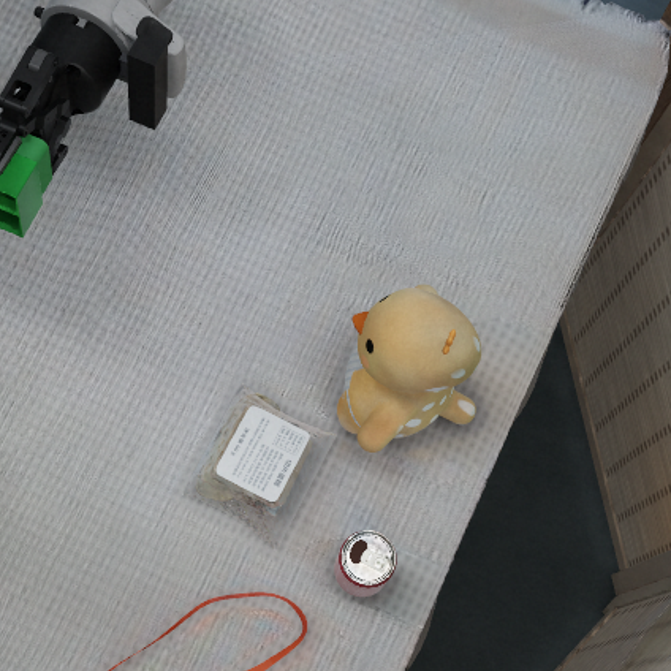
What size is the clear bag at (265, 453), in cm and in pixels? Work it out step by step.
Actual size ≈ 11.0 cm
Edges: (232, 516), (287, 414)
Size in pixels = √((287 − 232)² + (516 − 414)²) = 116 px
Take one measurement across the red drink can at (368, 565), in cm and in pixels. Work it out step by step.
Actual size ≈ 5.0 cm
Edges: (339, 550), (390, 576)
Size in pixels = √((390 − 339)² + (576 − 550)²) = 57 px
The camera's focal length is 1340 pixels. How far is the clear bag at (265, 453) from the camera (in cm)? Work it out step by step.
Distance from the camera = focal length × actual size / size in pixels = 1340 × 11.0 / 116 = 127.1 cm
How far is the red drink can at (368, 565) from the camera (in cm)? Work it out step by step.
Distance from the camera = focal length × actual size / size in pixels = 1340 × 5.0 / 57 = 117.5 cm
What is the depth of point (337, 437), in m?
1.301
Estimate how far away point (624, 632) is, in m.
1.709
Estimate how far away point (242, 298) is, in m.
1.337
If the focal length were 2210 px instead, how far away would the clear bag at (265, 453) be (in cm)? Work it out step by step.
Distance from the camera = focal length × actual size / size in pixels = 2210 × 11.0 / 116 = 209.6 cm
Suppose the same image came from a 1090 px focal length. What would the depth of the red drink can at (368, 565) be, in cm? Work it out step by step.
Distance from the camera = focal length × actual size / size in pixels = 1090 × 5.0 / 57 = 95.6 cm
